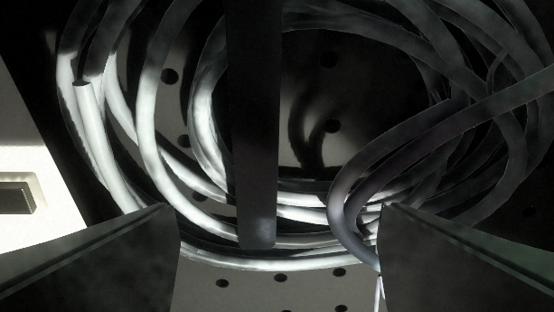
farther from camera: the dark strap at pixel (250,80) or the grey cable coil at pixel (527,75)? grey cable coil
farther from camera: point (479,237) or point (542,123)? point (542,123)
farther from camera: point (192,236) or point (352,217)? point (192,236)
